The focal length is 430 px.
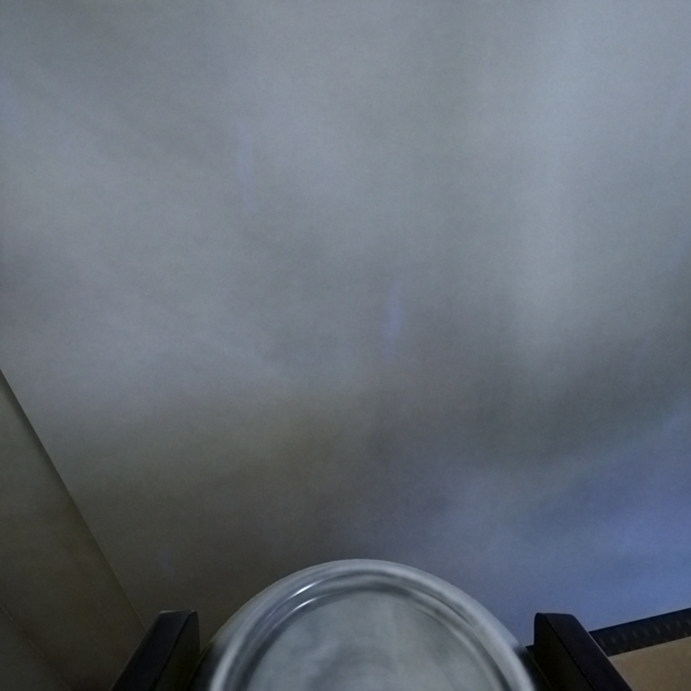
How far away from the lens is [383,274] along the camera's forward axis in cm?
45.6

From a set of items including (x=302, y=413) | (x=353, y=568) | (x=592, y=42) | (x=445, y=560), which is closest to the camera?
(x=353, y=568)

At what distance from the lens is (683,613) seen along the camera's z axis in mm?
931

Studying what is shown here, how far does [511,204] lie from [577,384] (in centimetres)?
27.7

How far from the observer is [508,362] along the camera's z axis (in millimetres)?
537

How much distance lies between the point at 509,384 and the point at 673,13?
0.40 metres

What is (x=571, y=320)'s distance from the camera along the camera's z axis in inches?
20.57

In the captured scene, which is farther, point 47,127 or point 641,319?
point 641,319

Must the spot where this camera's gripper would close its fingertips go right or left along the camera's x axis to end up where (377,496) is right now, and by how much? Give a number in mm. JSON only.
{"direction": "right", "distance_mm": 42}

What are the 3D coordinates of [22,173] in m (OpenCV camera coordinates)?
(-0.274, -0.146, 0.362)

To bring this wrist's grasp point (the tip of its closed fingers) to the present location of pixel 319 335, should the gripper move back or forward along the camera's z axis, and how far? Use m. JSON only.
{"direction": "forward", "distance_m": 0.390}

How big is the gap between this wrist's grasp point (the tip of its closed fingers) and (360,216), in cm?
38.6

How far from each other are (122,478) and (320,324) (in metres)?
0.32

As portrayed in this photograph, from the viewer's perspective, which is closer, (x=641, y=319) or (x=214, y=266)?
(x=214, y=266)

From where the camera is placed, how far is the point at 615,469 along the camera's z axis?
0.67 m

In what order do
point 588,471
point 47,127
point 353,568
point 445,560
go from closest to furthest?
point 353,568 < point 47,127 < point 588,471 < point 445,560

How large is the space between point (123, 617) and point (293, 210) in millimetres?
749

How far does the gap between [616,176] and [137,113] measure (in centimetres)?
46.7

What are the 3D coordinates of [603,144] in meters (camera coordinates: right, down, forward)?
(0.260, -0.202, 0.429)

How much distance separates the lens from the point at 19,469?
55.8 centimetres

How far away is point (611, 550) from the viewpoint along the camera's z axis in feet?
2.53

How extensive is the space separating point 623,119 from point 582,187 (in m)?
0.07

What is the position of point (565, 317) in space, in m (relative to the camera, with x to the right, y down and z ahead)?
(0.269, -0.034, 0.519)

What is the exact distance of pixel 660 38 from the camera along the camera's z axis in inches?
15.44

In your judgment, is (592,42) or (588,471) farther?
(588,471)

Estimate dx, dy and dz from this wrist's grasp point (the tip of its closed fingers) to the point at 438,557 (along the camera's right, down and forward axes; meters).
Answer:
(0.150, 0.289, 0.613)

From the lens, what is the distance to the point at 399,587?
8.3 centimetres
